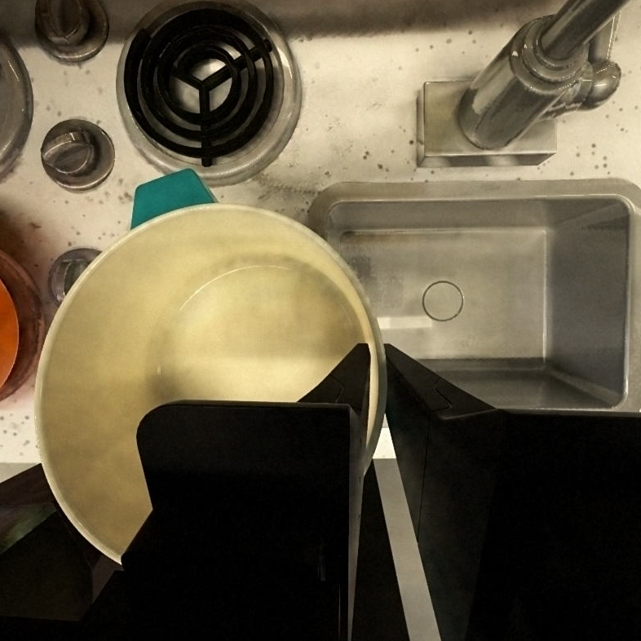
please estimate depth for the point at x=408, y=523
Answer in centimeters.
approximately 86.9 centimeters

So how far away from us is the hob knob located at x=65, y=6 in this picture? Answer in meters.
approximately 0.175 meters

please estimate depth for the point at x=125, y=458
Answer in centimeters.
approximately 12.7 centimeters

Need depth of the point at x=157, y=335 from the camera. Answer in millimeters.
approximately 157 millimeters

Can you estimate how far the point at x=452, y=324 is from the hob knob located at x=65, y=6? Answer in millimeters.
approximately 393 millimeters

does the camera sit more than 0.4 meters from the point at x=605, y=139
no

